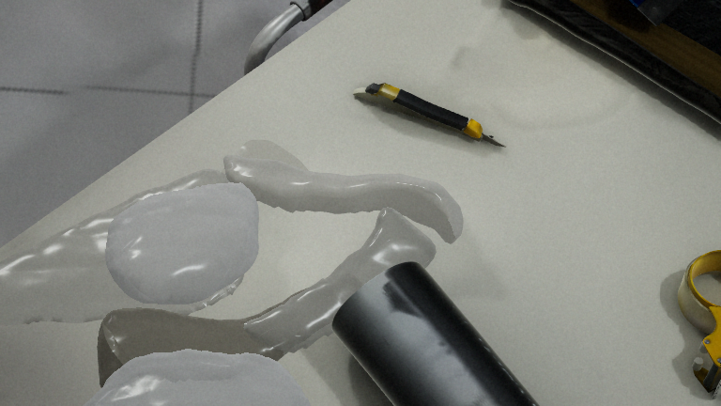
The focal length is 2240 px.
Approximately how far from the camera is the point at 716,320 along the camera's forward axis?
2.356 m

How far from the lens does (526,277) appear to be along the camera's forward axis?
7.980ft

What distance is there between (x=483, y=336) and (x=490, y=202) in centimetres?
17.3

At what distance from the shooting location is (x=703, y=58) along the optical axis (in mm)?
2553

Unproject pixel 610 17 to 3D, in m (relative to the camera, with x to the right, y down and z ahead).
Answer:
(0.288, -0.213, 2.578)

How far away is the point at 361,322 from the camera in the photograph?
2287 mm

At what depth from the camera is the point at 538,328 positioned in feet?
7.867

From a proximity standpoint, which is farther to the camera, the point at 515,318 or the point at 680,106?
the point at 680,106

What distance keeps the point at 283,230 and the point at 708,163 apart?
0.493 metres

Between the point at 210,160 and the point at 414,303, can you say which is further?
the point at 210,160

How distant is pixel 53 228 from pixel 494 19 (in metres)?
0.583

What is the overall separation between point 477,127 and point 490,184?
0.068m

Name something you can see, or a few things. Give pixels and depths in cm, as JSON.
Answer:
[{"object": "yellow tape dispenser", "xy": [704, 261], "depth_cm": 241.6}, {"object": "crumpled plastic wrap", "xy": [126, 273], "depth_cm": 229.9}, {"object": "black stretch film roll", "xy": [388, 322], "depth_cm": 227.4}]

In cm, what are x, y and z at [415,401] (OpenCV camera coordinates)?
(5.5, 19.9, 224.9)

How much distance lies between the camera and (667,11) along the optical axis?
2538 mm

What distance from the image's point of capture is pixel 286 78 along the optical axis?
255.7 centimetres

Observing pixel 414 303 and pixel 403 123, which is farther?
pixel 403 123

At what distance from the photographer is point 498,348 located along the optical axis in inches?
93.73
